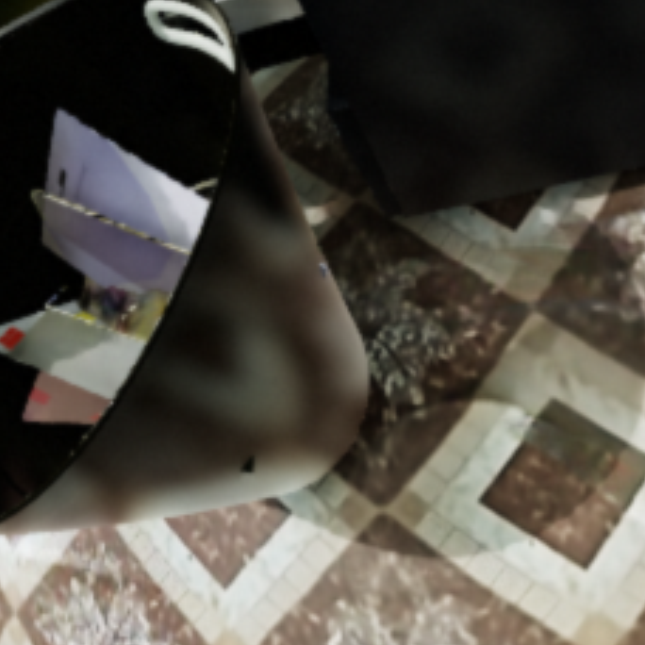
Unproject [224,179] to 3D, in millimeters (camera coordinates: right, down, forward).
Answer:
(-30, -41, 158)

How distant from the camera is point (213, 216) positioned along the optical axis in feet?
0.508

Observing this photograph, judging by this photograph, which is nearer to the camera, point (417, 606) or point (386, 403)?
point (417, 606)

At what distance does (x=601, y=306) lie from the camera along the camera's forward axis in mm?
381

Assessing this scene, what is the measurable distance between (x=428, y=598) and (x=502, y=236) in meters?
0.294

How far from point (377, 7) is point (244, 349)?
6.97 inches

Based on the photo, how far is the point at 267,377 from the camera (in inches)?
8.82

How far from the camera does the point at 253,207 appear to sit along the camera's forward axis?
0.182 metres

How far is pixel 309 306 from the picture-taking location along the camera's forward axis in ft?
0.844

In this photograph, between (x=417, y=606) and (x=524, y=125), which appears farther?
(x=417, y=606)

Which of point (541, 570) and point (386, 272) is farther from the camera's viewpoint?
point (386, 272)

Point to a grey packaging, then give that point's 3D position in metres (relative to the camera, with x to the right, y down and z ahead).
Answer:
[52, 346], at (-0.158, 0.022, 0.299)

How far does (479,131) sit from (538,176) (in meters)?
0.079

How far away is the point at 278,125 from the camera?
0.569 metres

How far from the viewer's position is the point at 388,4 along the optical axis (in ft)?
0.775

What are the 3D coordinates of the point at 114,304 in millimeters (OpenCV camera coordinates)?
(-139, -6, 354)

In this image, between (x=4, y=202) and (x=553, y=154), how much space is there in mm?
392

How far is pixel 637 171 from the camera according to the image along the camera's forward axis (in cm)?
40.0
